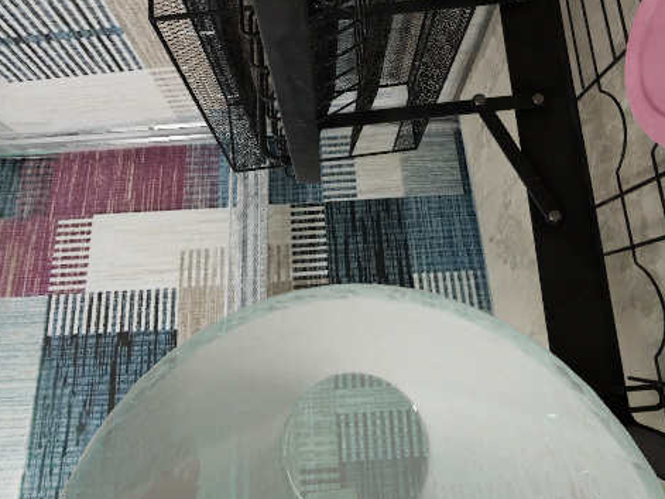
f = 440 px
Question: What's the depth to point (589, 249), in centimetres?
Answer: 32.7 centimetres

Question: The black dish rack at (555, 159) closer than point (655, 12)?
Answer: no

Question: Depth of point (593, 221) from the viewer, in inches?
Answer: 13.0 inches

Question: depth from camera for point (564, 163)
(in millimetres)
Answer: 338 millimetres

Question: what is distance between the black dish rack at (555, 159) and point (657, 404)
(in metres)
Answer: 0.192 metres

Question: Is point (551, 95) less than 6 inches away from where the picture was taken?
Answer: no

